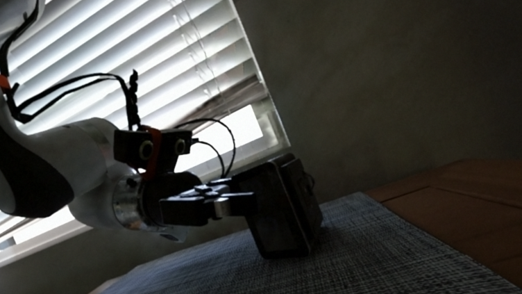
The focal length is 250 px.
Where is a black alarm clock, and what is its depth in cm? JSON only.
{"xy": [275, 238], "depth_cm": 25.7}
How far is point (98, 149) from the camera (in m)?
0.343
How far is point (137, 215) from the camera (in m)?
0.333
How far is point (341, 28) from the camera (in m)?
0.444
